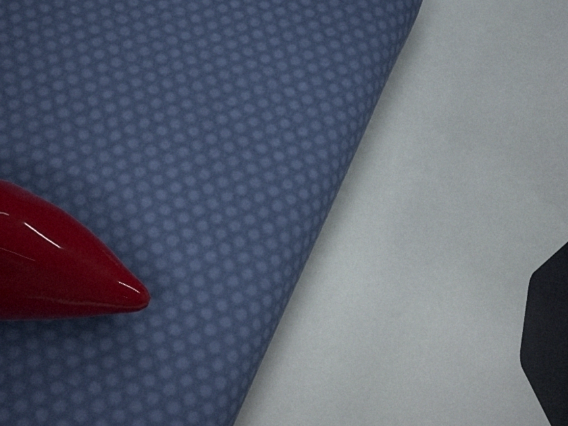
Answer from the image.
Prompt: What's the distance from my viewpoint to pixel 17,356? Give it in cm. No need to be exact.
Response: Estimated at 25 centimeters.

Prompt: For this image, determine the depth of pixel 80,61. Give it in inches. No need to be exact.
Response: Roughly 12 inches from the viewpoint.

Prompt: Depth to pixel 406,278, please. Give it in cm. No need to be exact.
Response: 31 centimeters.

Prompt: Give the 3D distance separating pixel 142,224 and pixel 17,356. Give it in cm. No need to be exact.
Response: About 6 centimeters apart.

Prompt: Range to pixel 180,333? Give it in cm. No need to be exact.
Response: Estimated at 26 centimeters.

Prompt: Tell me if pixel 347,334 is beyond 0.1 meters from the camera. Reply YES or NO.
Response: YES

